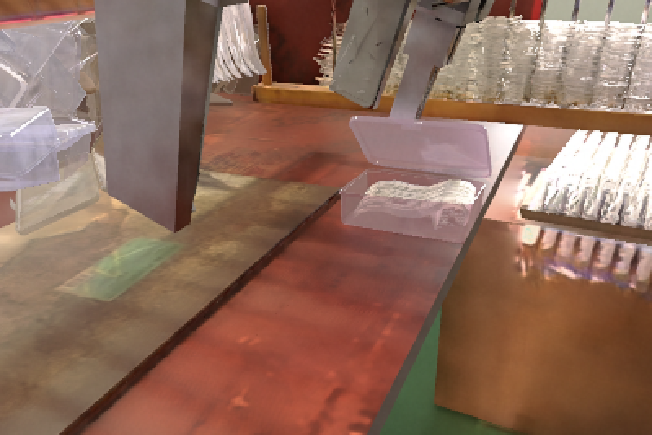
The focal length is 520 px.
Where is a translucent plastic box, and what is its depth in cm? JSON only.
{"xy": [449, 140], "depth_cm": 32.4}
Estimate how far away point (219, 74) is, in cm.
34.4
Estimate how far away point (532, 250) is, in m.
1.016
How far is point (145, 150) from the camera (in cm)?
8.5
